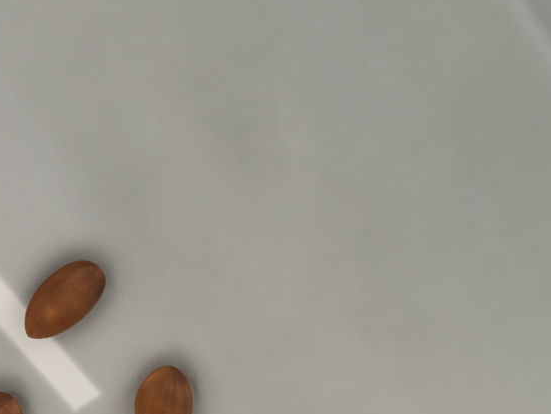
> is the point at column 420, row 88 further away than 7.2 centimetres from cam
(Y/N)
Y
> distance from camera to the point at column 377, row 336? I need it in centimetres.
18.0 centimetres
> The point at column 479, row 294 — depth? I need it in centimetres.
17.8 centimetres
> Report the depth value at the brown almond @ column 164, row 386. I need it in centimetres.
17.4 centimetres
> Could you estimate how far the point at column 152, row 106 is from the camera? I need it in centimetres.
16.2 centimetres
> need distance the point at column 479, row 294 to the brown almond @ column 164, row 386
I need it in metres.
0.064 metres
